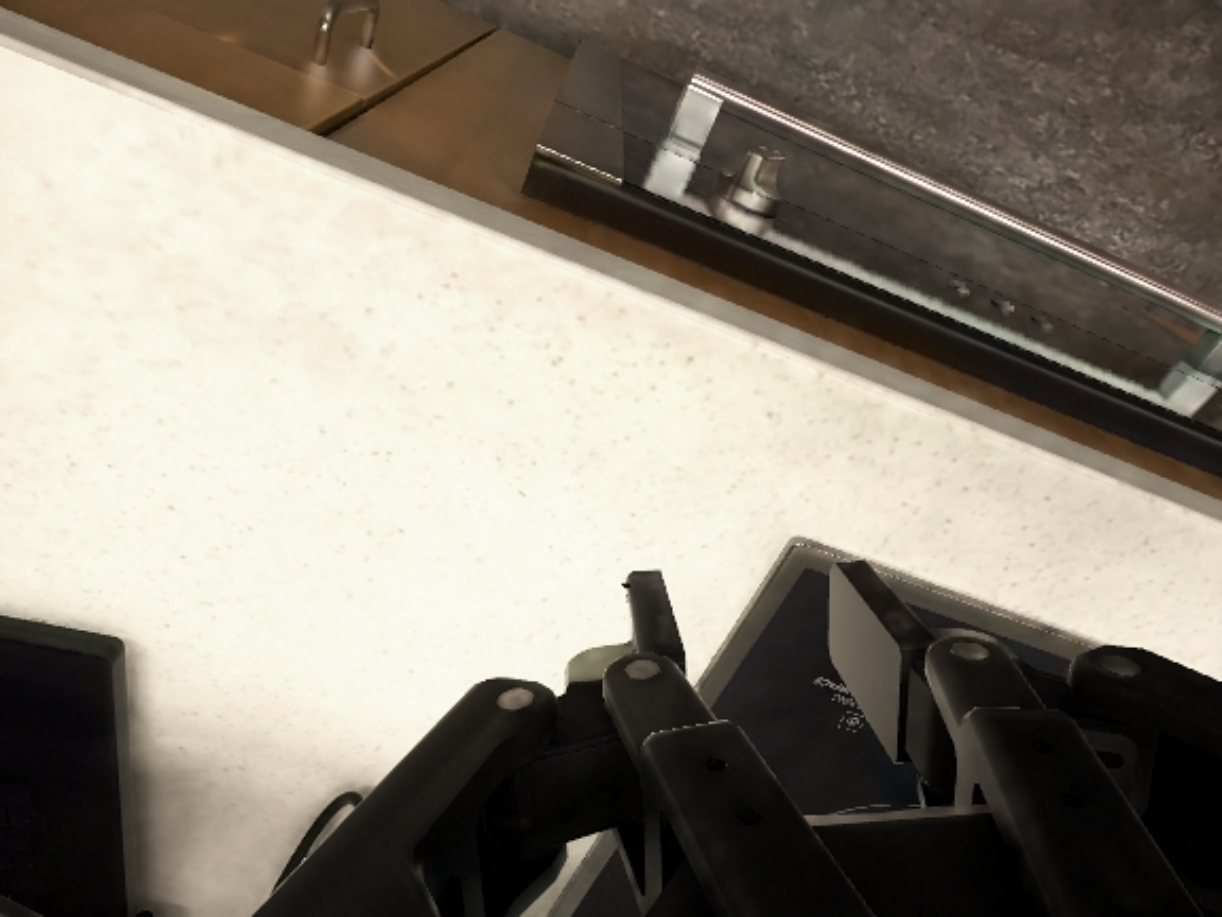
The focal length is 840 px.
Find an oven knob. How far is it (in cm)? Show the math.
Location: (739, 187)
Endpoints: (741, 207), (769, 151)
Apparent span = √((769 - 741)² + (207 - 151)²) = 63 px
Real span ≈ 3.5 cm
Distance from the camera = focal length × real span / apparent span = 840 × 3.5 / 63 = 46.7 cm
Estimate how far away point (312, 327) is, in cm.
29.1
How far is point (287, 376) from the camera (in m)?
0.300
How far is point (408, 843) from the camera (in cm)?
8.7
